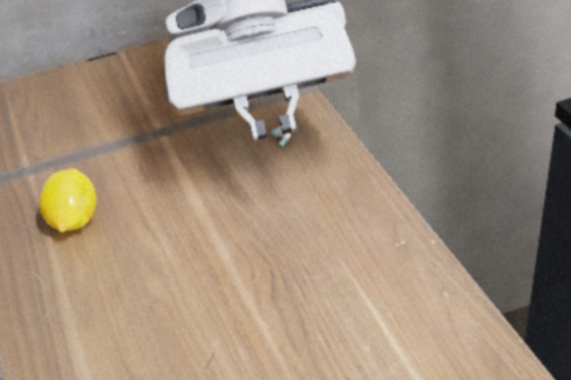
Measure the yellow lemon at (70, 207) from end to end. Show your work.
Real size ≈ 6.8 cm
Endpoints: (54, 173), (80, 226)
Size in pixels = √((80 − 54)² + (226 − 173)²) = 59 px
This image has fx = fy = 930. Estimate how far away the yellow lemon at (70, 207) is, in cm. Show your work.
Distance = focal length × real size / size in pixels = 930 × 6.8 / 59 = 107.2 cm
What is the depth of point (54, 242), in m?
1.038
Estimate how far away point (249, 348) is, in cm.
89.3
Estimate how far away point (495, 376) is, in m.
0.842
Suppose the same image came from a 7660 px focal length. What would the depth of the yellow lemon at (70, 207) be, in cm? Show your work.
Distance = focal length × real size / size in pixels = 7660 × 6.8 / 59 = 882.8 cm
